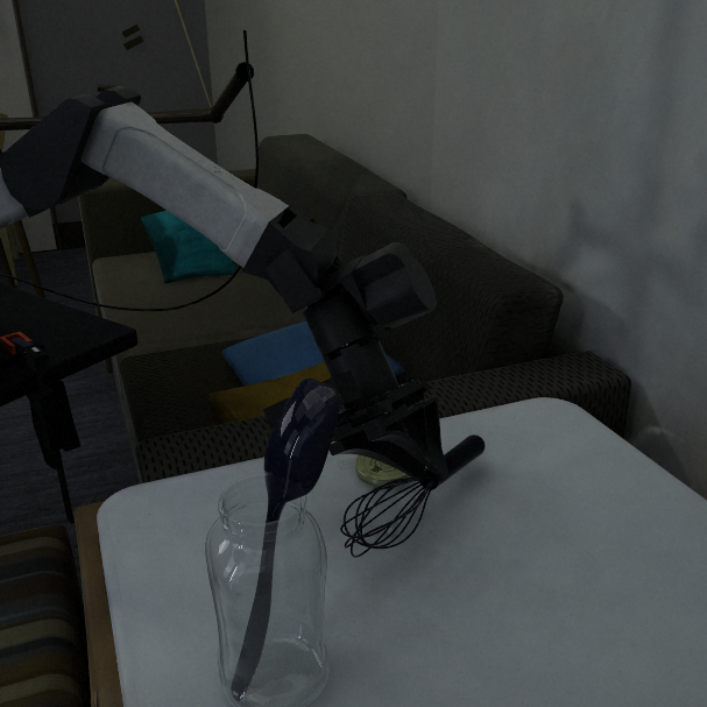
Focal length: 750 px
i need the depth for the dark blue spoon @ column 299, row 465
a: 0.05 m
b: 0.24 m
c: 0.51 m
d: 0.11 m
c
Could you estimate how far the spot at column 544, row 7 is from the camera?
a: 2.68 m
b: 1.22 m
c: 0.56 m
b
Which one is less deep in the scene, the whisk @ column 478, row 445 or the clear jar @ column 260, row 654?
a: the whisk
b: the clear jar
b
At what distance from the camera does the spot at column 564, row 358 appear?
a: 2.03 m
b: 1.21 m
b
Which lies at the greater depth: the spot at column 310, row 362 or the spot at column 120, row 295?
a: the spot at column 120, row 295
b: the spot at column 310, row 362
a
